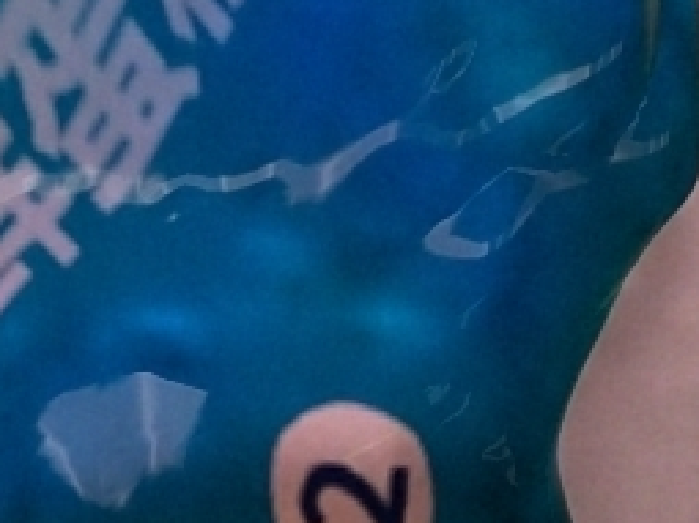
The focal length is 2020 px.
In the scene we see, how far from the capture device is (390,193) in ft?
0.583

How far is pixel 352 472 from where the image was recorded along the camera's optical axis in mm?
184

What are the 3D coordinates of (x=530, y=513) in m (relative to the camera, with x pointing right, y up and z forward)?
(0.017, -0.024, 0.190)

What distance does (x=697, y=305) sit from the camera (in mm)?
233

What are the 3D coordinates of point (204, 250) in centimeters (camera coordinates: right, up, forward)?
(-1.2, 0.1, 17.8)

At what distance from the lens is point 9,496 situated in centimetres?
18.3

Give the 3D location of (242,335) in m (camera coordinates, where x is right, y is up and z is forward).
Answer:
(-0.009, -0.006, 0.180)

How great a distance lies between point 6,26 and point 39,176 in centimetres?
1.4

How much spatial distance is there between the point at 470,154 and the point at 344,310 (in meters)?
0.018

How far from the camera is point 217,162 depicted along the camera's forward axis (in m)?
0.177

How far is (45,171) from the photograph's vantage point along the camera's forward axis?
0.581 ft

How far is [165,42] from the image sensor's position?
0.584 ft

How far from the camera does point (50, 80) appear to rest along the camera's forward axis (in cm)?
17.8

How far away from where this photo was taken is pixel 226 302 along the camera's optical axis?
17.9 cm
